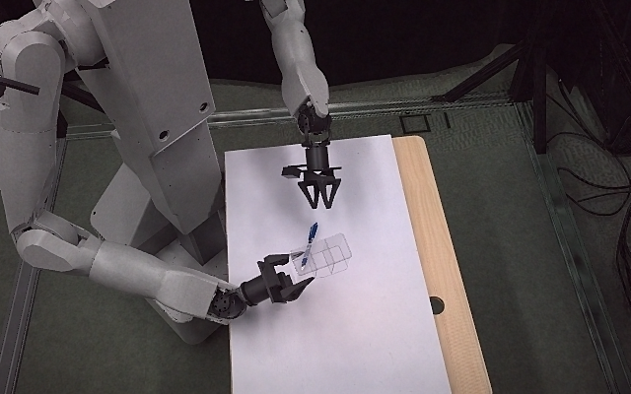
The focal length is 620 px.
real length of the clear pen holder: 0.14 metres
depth reading for the clear pen holder: 1.34 metres
